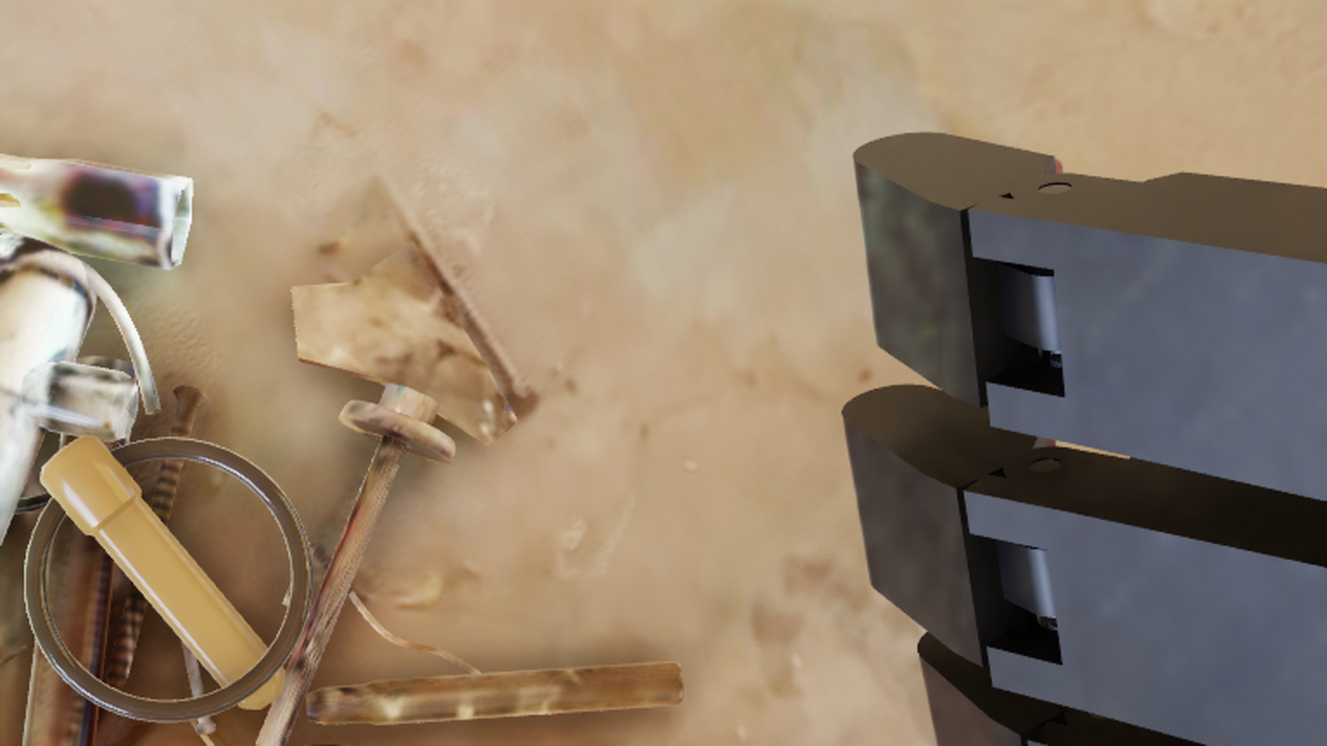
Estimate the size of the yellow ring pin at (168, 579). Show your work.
Real size ~ 4.9 cm
Opposite edges: (24, 576), (312, 582)
Size in pixels = sqrt((312 - 24)**2 + (582 - 576)**2) = 288 px
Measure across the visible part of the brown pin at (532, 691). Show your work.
Real size ~ 6.6 cm
Opposite edges: (305, 707), (682, 682)
Size in pixels = sqrt((682 - 305)**2 + (707 - 682)**2) = 378 px
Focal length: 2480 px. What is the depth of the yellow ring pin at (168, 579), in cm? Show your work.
Depth = focal length * real size / size in pixels = 2480 * 4.9 / 288 = 42.2 cm
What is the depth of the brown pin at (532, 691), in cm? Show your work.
Depth = focal length * real size / size in pixels = 2480 * 6.6 / 378 = 43.3 cm
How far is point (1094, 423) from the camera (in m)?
0.29
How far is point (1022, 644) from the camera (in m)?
0.31
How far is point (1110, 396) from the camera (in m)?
0.29
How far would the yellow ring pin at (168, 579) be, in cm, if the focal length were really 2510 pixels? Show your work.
Depth = focal length * real size / size in pixels = 2510 * 4.9 / 288 = 42.7 cm
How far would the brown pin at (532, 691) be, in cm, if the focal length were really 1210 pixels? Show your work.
Depth = focal length * real size / size in pixels = 1210 * 6.6 / 378 = 21.1 cm
